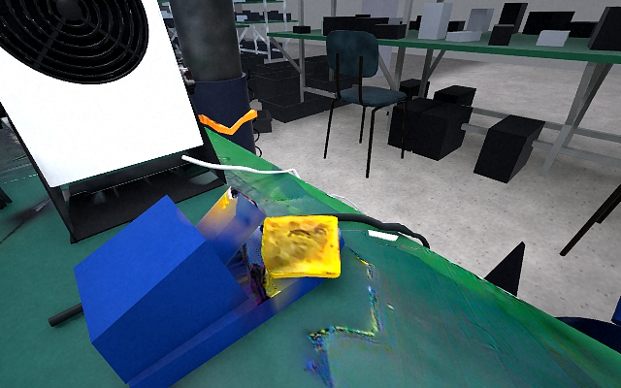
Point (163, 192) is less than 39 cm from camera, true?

Yep.

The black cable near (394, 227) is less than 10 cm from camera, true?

Nope.

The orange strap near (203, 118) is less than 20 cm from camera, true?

Nope.

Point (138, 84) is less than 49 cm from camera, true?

Yep.

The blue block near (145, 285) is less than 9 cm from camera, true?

Nope.

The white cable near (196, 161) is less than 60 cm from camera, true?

Yep.

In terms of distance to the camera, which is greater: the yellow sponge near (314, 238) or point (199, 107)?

Point (199, 107).

